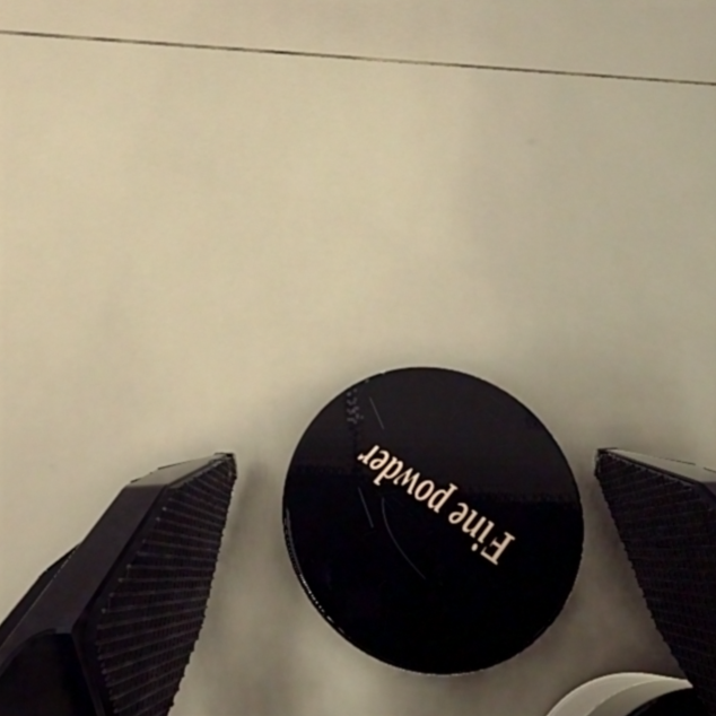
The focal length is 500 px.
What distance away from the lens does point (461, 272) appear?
14.2 cm

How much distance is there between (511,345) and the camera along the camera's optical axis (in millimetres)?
131

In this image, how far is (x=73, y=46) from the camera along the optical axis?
0.19 m

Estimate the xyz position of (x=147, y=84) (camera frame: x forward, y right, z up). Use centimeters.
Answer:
(18.1, -7.6, 9.9)

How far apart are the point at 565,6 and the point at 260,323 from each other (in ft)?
0.62

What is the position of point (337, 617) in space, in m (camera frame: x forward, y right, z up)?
(0.078, -0.003, -0.040)

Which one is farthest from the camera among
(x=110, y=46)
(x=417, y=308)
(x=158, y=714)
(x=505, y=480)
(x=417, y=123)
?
(x=110, y=46)

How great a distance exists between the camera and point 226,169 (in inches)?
6.33

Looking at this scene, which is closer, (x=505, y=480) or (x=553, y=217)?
(x=505, y=480)

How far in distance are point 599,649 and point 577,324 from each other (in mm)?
76

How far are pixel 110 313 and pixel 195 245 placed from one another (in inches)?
1.20

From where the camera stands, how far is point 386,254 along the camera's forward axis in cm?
14.5

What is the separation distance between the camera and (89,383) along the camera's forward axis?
125mm

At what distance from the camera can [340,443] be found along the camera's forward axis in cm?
9.1

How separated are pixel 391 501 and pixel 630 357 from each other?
8.2cm

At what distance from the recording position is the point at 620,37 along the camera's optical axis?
0.20m

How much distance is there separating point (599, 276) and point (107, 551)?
136mm

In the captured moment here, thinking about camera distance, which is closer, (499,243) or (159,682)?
(159,682)

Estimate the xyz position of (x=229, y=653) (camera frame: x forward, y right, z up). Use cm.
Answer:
(9.8, -2.5, -5.8)

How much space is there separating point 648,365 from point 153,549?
12.1cm

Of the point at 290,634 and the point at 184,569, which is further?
the point at 290,634

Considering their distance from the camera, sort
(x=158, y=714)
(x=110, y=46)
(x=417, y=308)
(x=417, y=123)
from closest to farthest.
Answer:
(x=158, y=714) < (x=417, y=308) < (x=417, y=123) < (x=110, y=46)

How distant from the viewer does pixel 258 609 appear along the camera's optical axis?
0.334ft
